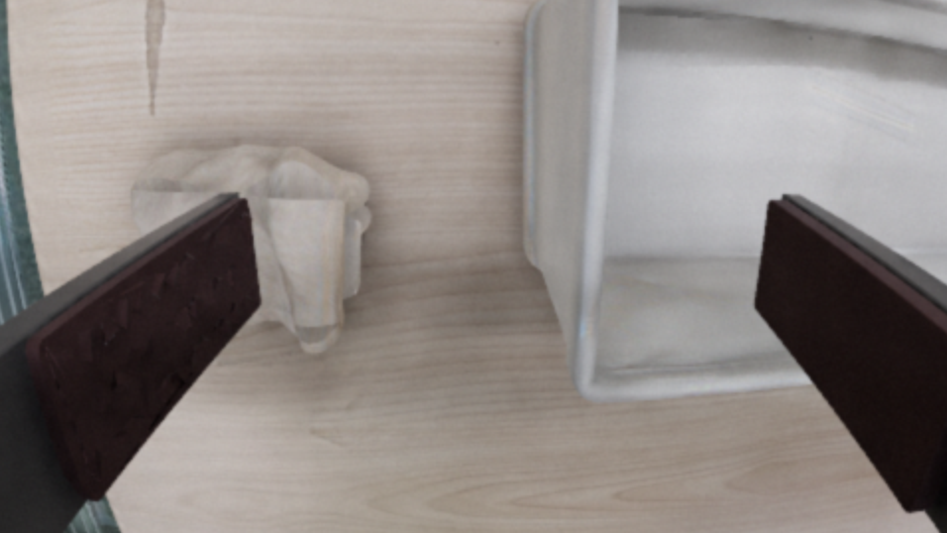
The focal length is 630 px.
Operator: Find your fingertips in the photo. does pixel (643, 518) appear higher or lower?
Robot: Pixel (643, 518) is lower in the photo.
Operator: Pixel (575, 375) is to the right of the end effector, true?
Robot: yes
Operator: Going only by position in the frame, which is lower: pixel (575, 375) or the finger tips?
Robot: In the frame, pixel (575, 375) appears lower than the finger tips.
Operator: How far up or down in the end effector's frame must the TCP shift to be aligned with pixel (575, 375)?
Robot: Go 1.6 inches down.
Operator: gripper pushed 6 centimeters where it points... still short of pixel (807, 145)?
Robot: yes
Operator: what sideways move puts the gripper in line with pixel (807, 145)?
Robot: 4.3 inches to the right or so.
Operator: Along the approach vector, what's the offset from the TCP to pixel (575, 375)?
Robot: 1.3 inches forward.
